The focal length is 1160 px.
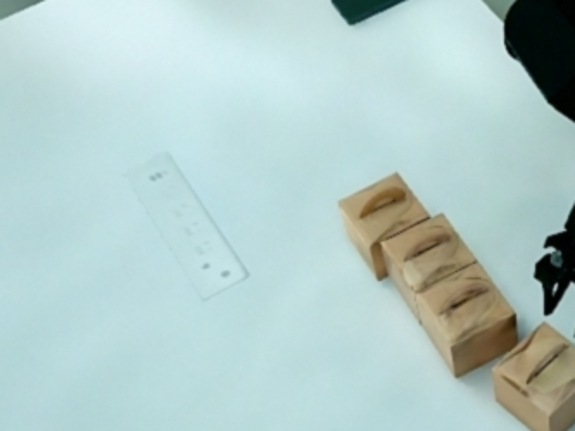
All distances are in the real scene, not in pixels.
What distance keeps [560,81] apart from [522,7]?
137 mm

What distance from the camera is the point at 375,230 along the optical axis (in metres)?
1.565

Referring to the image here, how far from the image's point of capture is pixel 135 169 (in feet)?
6.047

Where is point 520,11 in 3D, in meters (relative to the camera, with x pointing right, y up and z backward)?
(0.290, 0.255, -1.439)

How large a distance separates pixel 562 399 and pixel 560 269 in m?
0.208

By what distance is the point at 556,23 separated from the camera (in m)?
1.387

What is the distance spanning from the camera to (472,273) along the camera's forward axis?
1491mm

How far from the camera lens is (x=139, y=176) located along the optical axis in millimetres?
1833

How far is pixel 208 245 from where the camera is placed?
1720 millimetres

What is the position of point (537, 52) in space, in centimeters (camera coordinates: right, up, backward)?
(30.3, 19.8, -139.4)

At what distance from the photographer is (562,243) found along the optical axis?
1.305m

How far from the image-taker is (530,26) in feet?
4.650
